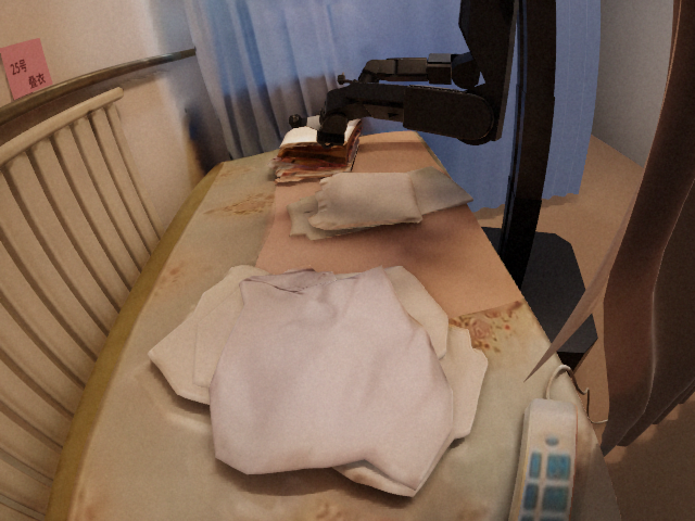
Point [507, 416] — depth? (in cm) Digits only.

40

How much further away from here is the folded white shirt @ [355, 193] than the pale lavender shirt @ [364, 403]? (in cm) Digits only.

46

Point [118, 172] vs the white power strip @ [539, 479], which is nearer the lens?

white power strip @ [539, 479]

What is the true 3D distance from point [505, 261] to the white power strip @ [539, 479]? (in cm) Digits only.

74

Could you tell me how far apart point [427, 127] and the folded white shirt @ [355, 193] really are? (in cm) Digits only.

33

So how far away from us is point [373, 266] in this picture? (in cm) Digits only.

69

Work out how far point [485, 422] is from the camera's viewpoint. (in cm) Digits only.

40

